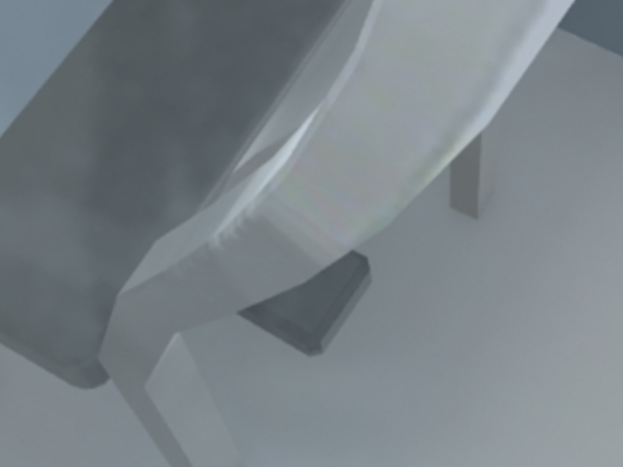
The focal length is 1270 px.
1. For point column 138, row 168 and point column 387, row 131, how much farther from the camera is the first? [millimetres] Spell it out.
three hundred seventy-eight millimetres
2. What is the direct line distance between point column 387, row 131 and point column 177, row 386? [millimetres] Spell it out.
four hundred five millimetres
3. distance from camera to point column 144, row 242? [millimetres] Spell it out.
five hundred ninety-nine millimetres
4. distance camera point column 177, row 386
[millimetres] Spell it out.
six hundred twenty-five millimetres
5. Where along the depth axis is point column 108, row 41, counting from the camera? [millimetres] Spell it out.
six hundred fifty-three millimetres
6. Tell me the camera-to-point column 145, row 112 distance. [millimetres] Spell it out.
six hundred thirty-one millimetres
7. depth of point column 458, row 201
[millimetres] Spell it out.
one thousand sixty-eight millimetres
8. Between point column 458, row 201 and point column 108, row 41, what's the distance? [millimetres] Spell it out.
four hundred seventy-nine millimetres
